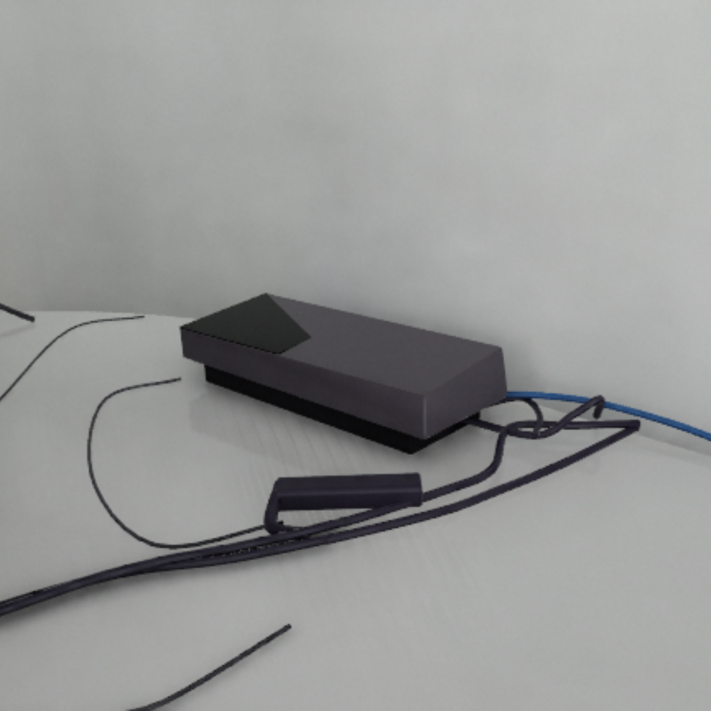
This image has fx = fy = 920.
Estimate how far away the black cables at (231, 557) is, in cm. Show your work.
Physical size: about 12.3 cm
Edges: (121, 577), (327, 540)
Size in the image = sqrt((327 - 121)^2 + (577 - 540)^2) = 209 px
Distance = focal length * physical size / size in the image = 920 * 12.3 / 209 = 54.1 cm
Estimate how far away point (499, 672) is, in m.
0.455
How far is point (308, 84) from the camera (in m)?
0.824
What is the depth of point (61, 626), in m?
0.499
